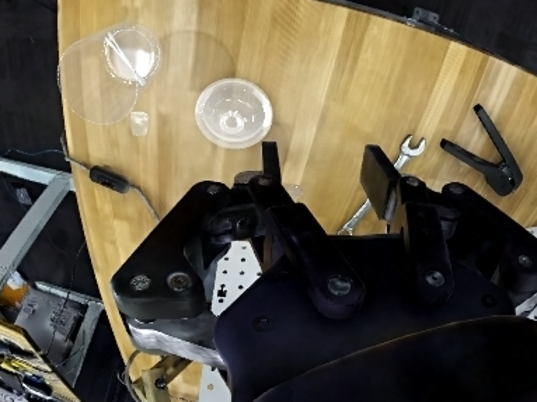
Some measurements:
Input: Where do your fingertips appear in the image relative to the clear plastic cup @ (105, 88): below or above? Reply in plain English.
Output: In the image, the fingertips are below the clear plastic cup @ (105, 88).
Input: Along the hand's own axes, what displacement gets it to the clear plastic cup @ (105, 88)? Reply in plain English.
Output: Measured from the fingertips in the end effector's frame, the clear plastic cup @ (105, 88) lies 0.207 metres to the left, 0.014 metres down and 0.203 metres forward.
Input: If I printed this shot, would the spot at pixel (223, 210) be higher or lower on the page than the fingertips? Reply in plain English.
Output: The spot at pixel (223, 210) is lower in the shot.
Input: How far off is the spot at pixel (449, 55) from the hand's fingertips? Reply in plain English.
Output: That's about 0.299 metres.
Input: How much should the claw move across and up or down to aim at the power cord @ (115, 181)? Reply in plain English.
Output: Shift it 0.233 metres to the left and 0.159 metres down.
